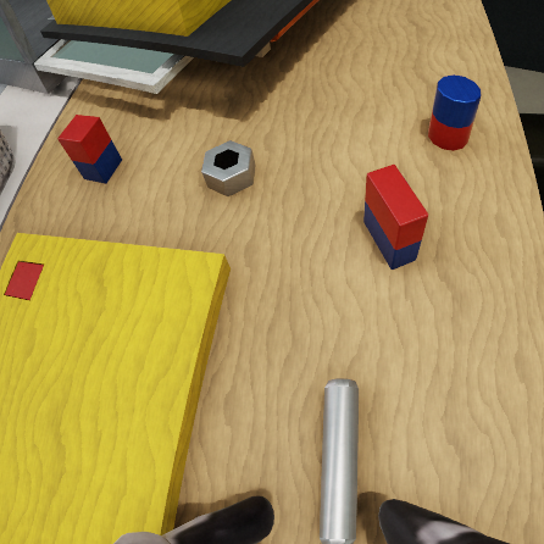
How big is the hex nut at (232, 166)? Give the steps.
Physical size: about 2.4 cm
Edges: (205, 179), (253, 157)
Apparent size = sqrt((253 - 205)^2 + (179 - 157)^2) = 53 px
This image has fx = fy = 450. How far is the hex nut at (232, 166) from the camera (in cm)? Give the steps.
Depth = focal length * physical size / apparent size = 450 * 2.4 / 53 = 20.4 cm
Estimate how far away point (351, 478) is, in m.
0.131
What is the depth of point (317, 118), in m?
0.218
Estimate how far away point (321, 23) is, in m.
0.263
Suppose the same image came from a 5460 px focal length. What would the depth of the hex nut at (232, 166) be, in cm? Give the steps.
Depth = focal length * physical size / apparent size = 5460 * 2.4 / 53 = 247.2 cm
